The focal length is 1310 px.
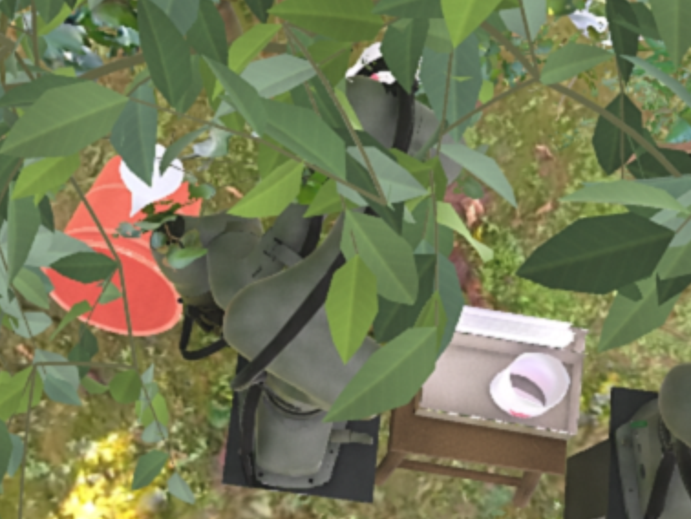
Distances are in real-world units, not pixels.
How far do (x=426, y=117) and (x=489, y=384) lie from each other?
0.635 metres

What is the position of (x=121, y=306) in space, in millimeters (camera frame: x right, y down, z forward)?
(-441, 92, 2567)

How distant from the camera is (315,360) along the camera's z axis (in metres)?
1.752

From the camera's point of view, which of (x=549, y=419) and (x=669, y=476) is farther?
(x=549, y=419)

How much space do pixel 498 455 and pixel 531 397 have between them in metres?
0.117

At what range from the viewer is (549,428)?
2281 mm

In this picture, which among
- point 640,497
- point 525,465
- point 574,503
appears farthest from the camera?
point 574,503

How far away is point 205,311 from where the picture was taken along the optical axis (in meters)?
2.184

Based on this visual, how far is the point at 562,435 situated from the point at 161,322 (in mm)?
778

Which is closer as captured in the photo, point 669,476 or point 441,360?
point 669,476

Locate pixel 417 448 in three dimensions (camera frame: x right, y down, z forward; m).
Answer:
(0.121, 0.321, 2.253)

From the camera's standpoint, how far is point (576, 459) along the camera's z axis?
254.9cm

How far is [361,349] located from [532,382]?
0.622 meters

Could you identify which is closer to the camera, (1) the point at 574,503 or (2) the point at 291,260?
(2) the point at 291,260

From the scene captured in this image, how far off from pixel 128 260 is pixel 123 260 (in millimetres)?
11

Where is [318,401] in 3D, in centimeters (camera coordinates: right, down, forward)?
(-3.7, 19.4, 180.3)

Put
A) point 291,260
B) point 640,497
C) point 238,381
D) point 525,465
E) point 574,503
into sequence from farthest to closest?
point 574,503 → point 525,465 → point 640,497 → point 291,260 → point 238,381

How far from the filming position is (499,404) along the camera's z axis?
2268 mm

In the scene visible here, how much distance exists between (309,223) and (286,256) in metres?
0.068

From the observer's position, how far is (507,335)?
220.4 centimetres

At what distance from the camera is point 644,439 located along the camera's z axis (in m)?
2.098

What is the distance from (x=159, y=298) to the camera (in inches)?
100.55

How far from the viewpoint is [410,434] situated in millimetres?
2259
